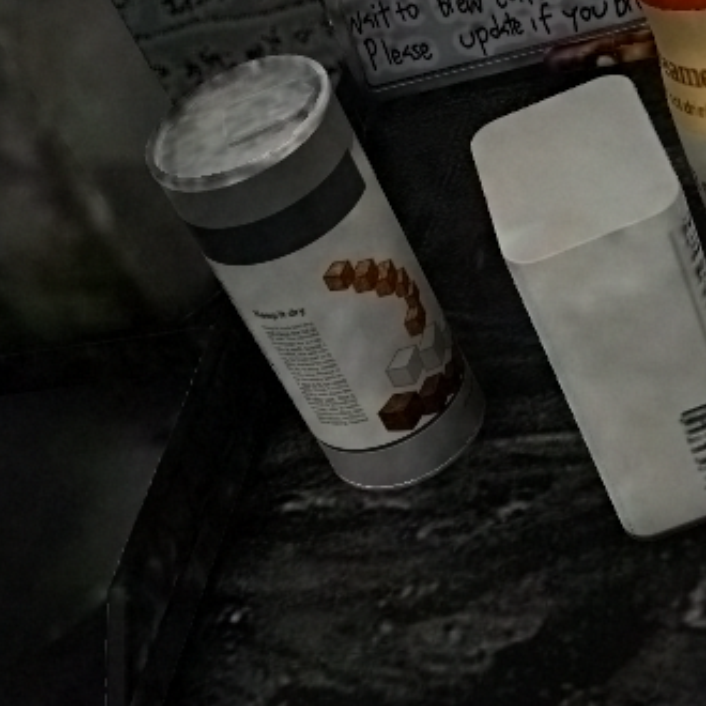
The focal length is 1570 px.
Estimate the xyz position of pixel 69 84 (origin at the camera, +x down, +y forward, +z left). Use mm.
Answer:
(-116, 697, 123)

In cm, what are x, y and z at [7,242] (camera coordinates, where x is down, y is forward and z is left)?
(-5.2, 76.2, 16.4)

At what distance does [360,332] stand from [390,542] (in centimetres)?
9.7

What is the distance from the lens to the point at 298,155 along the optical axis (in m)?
0.590

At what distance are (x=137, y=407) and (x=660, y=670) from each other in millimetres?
320

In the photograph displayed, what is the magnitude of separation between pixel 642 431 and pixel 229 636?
208 millimetres

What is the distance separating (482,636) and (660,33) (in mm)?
254

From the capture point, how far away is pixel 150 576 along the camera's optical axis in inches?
26.13

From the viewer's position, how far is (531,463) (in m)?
0.672

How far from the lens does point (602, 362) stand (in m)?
0.552

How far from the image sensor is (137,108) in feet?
2.354

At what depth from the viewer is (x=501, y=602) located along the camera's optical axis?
62.2 centimetres

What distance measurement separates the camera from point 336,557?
67.9 cm

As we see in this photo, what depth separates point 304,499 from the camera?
0.714 metres

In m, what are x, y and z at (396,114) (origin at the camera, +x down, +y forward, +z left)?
(-0.138, 0.922, -0.026)

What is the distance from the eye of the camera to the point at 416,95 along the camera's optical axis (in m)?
0.929
